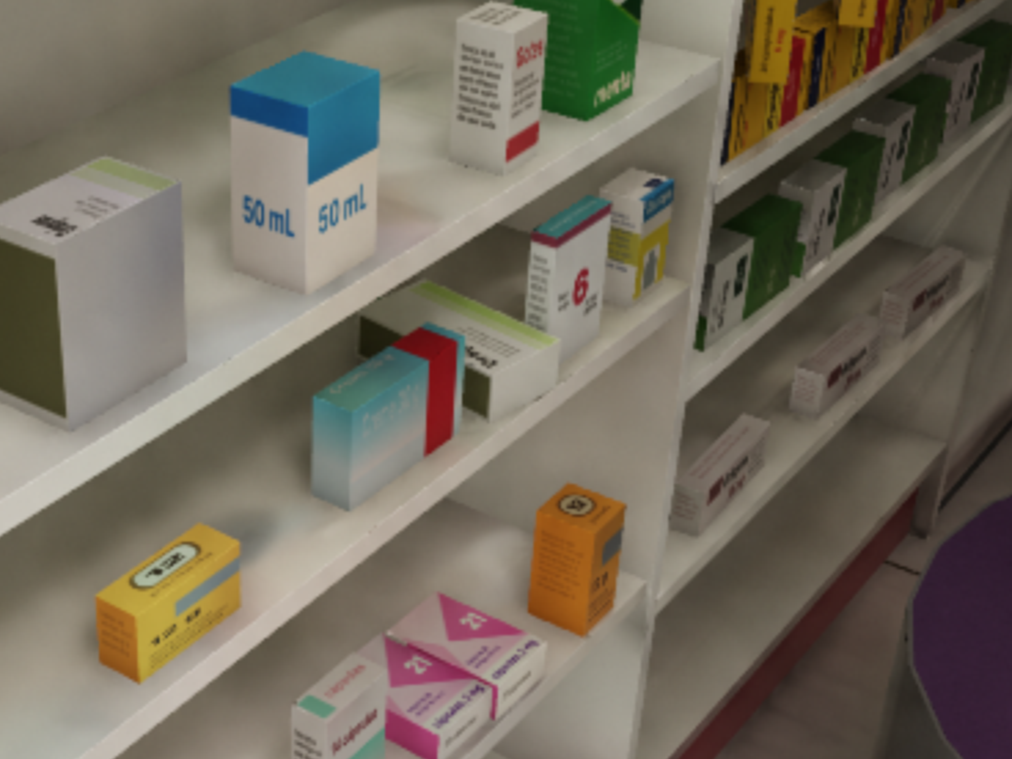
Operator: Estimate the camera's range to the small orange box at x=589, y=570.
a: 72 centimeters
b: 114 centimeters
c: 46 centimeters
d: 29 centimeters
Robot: b
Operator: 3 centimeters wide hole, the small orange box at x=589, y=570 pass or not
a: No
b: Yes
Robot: a
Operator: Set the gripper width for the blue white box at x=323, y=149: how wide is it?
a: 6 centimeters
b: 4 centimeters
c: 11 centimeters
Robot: a
